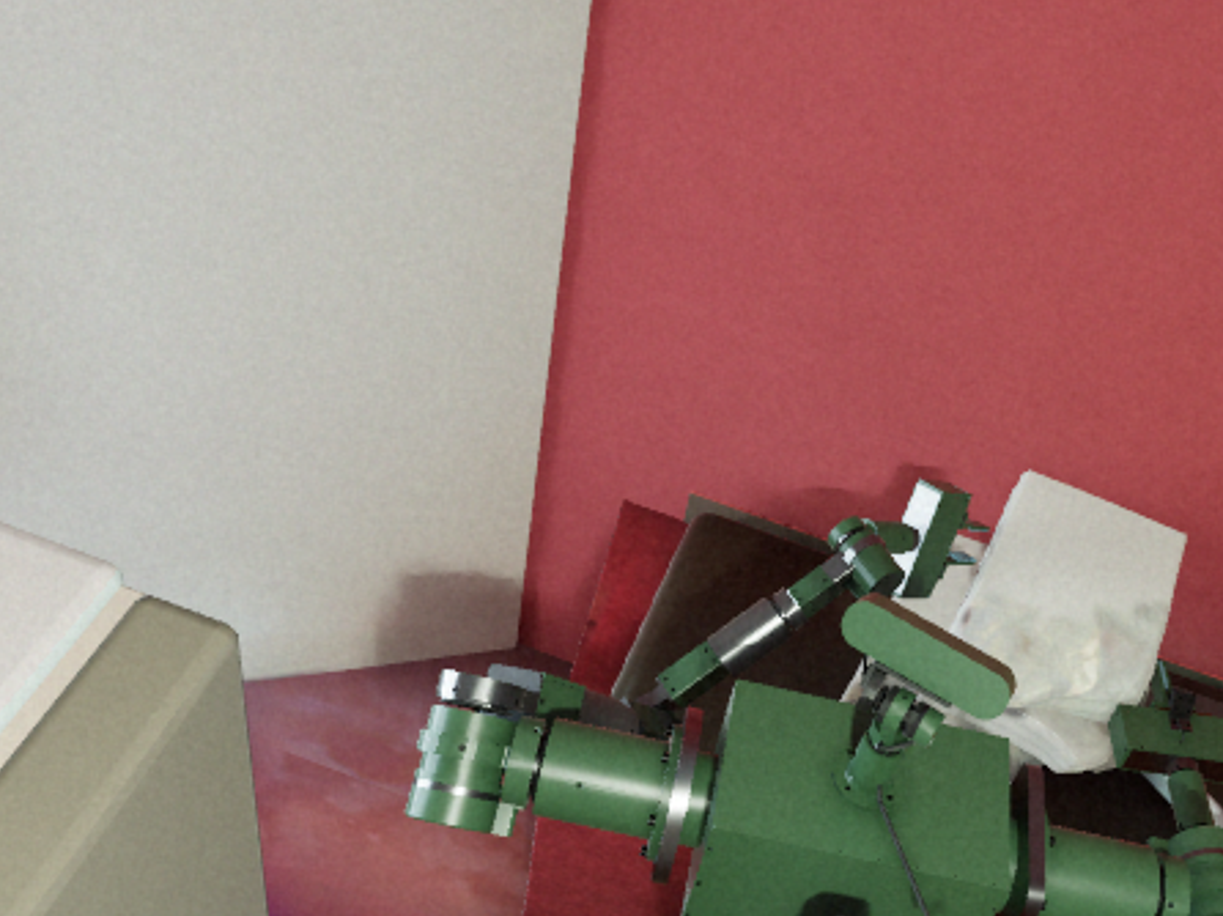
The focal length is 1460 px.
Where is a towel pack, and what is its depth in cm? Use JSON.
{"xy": [1051, 555], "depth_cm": 196.2}
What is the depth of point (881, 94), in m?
1.789
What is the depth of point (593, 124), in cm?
194.4
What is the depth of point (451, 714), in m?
1.367
